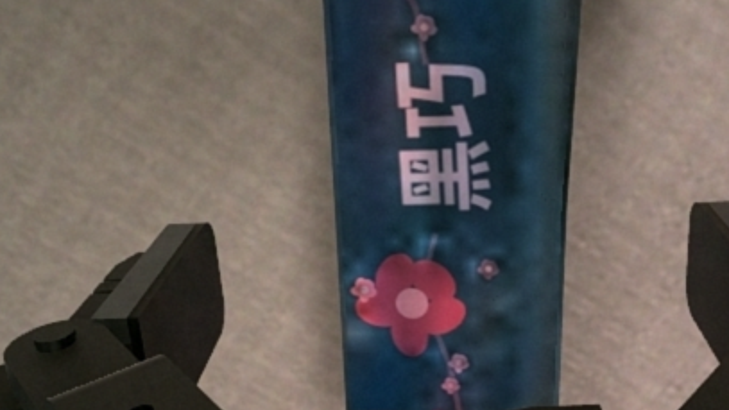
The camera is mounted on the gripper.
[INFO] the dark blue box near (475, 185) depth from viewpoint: 184 millimeters
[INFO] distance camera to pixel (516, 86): 175 millimeters
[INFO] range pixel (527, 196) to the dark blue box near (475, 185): 12 millimeters
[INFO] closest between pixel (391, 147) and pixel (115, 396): pixel (115, 396)
